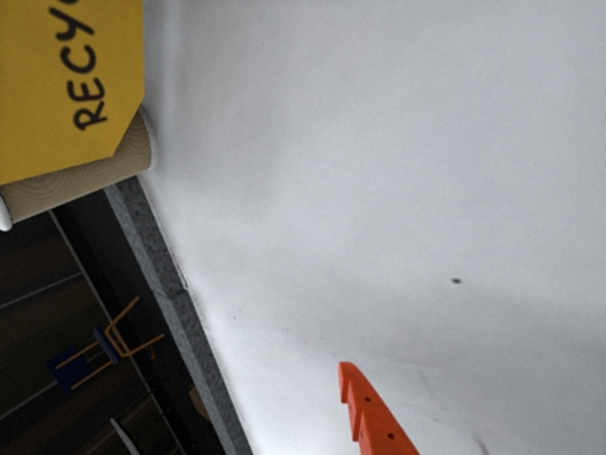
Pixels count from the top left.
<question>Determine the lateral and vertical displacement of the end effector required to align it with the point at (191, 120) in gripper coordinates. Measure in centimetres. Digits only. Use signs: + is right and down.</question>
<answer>(-6.3, -7.7)</answer>
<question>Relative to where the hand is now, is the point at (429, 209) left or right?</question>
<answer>right</answer>
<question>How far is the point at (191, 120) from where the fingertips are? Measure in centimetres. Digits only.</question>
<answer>14.3</answer>
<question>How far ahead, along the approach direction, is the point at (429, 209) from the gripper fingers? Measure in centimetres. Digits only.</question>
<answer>2.7</answer>
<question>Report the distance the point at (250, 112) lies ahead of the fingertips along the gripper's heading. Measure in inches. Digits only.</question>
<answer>2.9</answer>
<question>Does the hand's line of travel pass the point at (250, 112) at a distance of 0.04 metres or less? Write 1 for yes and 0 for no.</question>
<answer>0</answer>
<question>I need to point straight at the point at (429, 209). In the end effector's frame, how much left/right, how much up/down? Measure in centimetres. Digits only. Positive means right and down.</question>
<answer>(5.1, -4.7)</answer>
